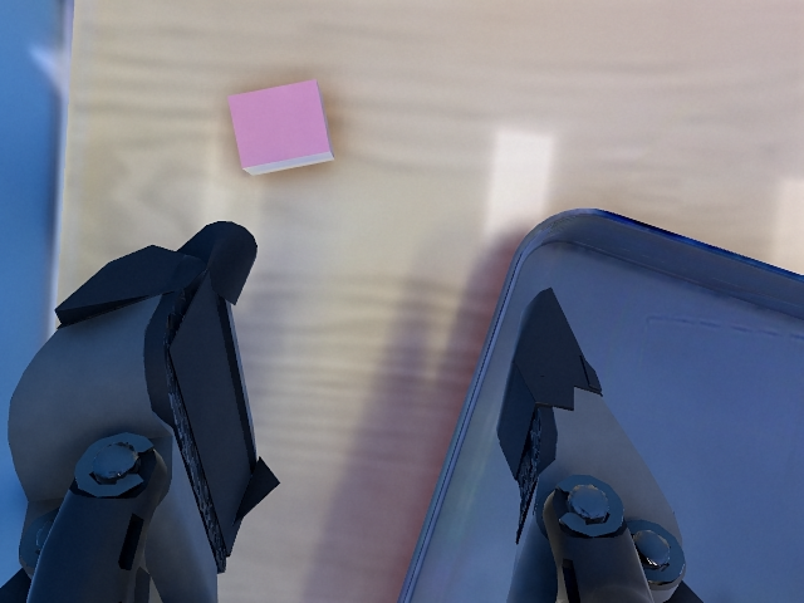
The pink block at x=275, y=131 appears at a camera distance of 21.0cm.
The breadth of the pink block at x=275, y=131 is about 3.0cm.
